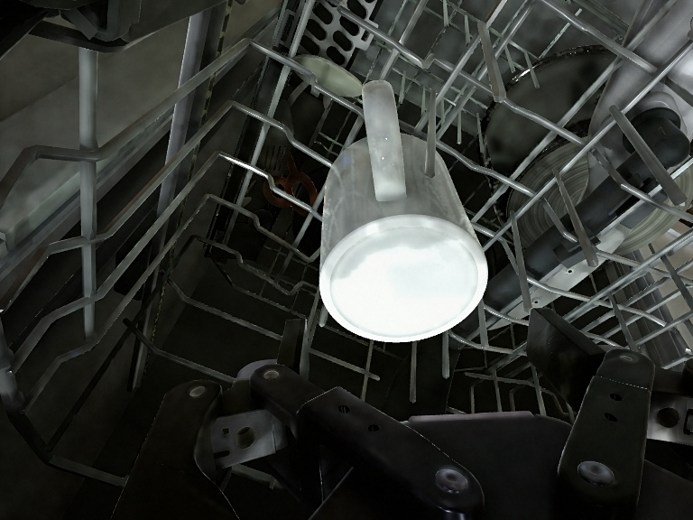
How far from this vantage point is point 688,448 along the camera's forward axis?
112 mm

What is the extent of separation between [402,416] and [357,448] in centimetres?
29.8

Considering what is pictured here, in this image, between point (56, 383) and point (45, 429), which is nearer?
point (56, 383)

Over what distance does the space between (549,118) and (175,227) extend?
39.7cm

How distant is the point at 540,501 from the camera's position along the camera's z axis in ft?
0.242

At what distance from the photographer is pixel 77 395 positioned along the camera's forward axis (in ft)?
1.265

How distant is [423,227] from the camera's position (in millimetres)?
178

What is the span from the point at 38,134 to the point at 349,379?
794 mm

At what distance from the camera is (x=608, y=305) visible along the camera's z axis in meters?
0.309

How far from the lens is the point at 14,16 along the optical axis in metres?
0.083

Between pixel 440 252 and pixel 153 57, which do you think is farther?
pixel 153 57

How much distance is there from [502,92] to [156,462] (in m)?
0.152

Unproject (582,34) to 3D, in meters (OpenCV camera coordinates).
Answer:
(0.319, -0.305, 0.556)

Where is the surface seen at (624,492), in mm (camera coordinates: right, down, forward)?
(46, 38, 68)

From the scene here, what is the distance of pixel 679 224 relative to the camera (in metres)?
0.775

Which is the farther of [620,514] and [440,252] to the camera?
[440,252]

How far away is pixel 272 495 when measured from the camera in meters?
0.736

